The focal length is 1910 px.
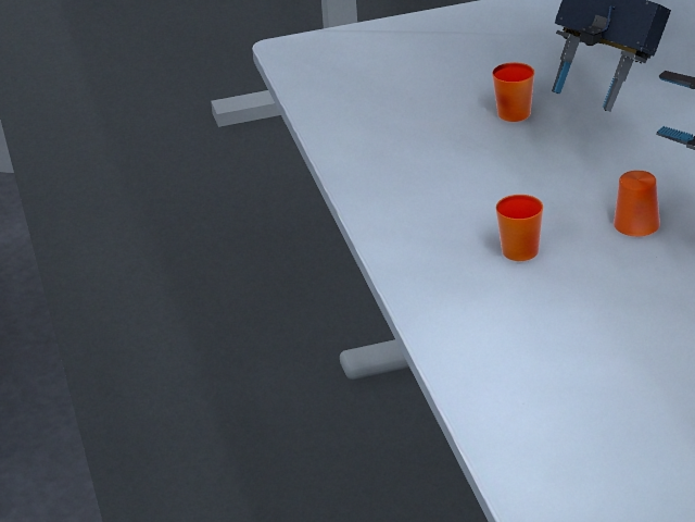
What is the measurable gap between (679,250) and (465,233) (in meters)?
0.316

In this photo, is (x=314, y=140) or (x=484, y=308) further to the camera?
(x=314, y=140)

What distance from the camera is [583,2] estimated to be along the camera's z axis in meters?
2.889

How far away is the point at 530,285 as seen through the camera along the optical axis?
2730mm

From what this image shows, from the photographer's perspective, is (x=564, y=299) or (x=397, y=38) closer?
(x=564, y=299)

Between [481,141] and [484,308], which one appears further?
[481,141]

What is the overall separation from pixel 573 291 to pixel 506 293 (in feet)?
0.312

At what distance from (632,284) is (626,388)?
243 mm

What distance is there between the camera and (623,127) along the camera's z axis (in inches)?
121.39

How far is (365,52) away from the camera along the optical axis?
3.358 m

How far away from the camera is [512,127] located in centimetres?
310.7

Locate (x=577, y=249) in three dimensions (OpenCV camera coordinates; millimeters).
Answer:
(336, -17, 2799)

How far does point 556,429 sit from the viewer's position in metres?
2.458

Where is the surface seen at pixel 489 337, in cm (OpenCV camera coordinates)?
(19.5, 10.5, 263.2)

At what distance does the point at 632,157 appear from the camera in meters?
3.006

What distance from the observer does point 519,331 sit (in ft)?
8.662

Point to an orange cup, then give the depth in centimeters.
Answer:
[508, 92], 308.5 centimeters

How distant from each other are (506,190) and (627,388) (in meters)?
0.524
